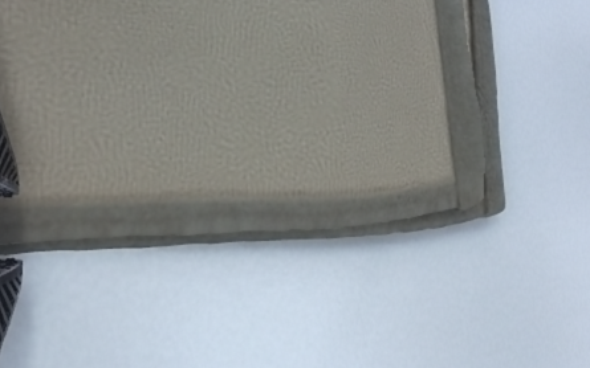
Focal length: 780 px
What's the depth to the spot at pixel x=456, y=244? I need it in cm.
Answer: 32.9 cm.
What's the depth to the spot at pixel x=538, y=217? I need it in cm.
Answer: 37.0 cm.
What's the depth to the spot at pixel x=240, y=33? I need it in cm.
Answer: 25.2 cm.
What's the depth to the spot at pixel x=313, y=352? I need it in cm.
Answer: 27.4 cm.
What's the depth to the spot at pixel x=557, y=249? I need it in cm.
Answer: 37.8 cm.
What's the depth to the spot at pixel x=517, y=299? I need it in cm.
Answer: 35.4 cm.
